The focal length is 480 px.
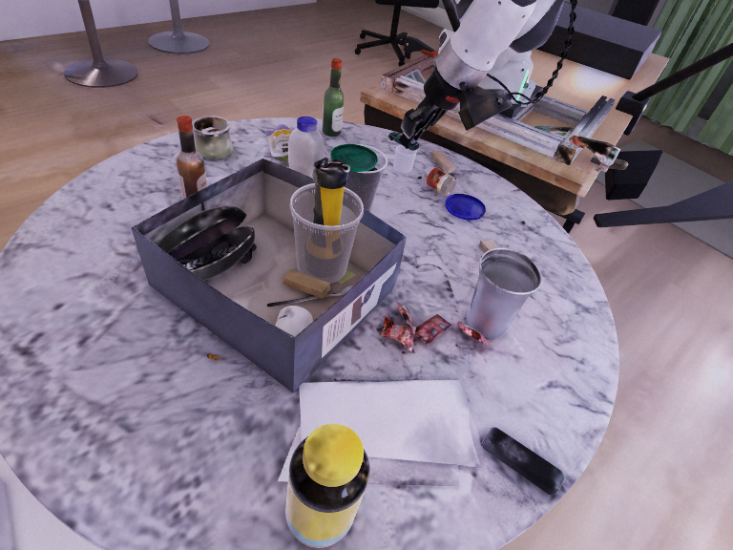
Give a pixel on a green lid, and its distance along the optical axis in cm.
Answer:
[350, 154], 89.6 cm

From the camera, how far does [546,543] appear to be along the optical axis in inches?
50.53

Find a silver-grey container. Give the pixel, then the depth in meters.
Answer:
(501, 283), 0.793 meters

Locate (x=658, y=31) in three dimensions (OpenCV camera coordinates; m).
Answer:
(1.060, -0.887, 1.756)

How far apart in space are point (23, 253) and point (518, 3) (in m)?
0.875

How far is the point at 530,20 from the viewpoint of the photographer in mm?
822

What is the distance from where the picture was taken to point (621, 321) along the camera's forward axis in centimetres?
192.5

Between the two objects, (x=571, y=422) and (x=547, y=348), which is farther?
(x=547, y=348)

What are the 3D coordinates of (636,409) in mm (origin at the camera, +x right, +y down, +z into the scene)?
(910, 452, 1630)

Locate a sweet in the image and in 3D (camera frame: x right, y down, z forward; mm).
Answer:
(395, 329), at (45, 85, 749)

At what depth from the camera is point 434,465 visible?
0.617 metres

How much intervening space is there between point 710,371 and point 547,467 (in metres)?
1.579

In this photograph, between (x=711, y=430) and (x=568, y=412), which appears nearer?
(x=568, y=412)

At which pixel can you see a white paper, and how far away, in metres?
[443, 404], 0.681 metres

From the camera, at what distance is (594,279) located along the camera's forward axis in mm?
923

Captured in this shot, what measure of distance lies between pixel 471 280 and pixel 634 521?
100.3cm

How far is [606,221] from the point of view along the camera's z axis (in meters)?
1.328

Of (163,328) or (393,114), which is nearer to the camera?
(163,328)

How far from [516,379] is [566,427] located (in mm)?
93

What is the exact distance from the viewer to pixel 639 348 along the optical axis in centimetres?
183.3

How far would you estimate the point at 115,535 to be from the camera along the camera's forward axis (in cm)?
51.9

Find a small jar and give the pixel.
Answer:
[435, 182]
